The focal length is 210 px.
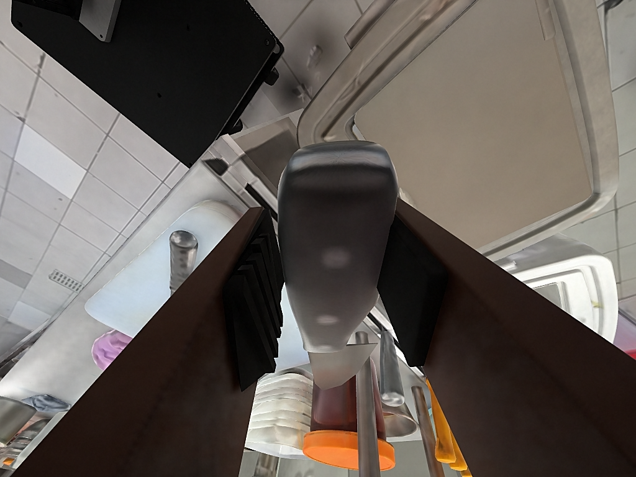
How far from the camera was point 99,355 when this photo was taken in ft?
1.588

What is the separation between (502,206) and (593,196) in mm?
155

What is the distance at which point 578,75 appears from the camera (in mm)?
280

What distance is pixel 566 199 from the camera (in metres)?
0.356

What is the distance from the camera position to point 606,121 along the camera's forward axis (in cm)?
30.1

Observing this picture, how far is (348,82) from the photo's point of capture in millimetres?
304

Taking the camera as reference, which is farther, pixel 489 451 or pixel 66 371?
pixel 66 371

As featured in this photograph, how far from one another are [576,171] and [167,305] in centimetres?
53.8

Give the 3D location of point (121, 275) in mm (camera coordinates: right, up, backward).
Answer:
(-298, -56, -316)

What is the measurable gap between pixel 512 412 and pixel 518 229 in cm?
52.2

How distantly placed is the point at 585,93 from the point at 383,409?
607mm

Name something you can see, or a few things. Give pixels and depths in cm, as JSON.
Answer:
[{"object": "knife", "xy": [322, 192], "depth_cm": 3.9}]

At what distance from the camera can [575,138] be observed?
0.306 m

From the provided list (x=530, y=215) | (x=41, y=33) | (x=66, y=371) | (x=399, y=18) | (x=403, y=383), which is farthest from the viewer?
(x=66, y=371)

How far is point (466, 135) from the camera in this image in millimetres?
317

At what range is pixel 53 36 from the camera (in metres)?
0.546

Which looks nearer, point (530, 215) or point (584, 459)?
point (584, 459)

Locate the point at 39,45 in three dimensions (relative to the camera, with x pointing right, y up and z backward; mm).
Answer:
(-747, 517, -559)
